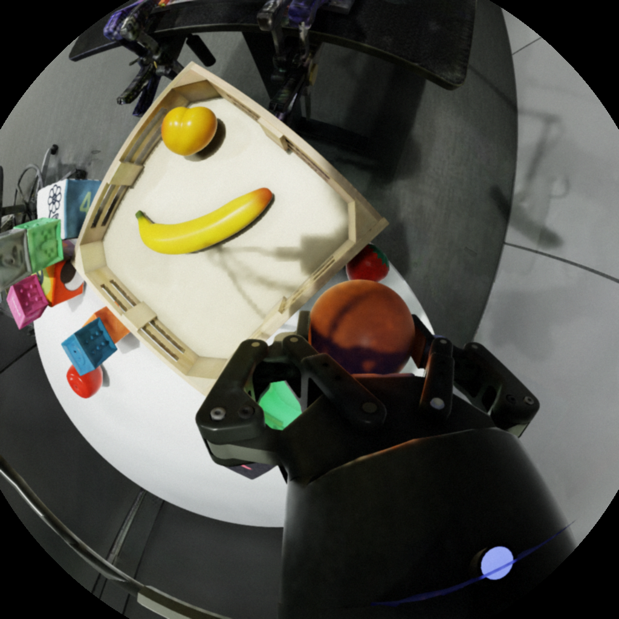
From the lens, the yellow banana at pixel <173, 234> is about 23.0 cm away.
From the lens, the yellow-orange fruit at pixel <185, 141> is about 18.4 cm away.
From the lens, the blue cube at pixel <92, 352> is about 22.8 cm away.
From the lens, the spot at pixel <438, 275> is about 101.8 cm away.
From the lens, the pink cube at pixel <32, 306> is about 18.8 cm away.
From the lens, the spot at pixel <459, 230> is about 93.6 cm away.
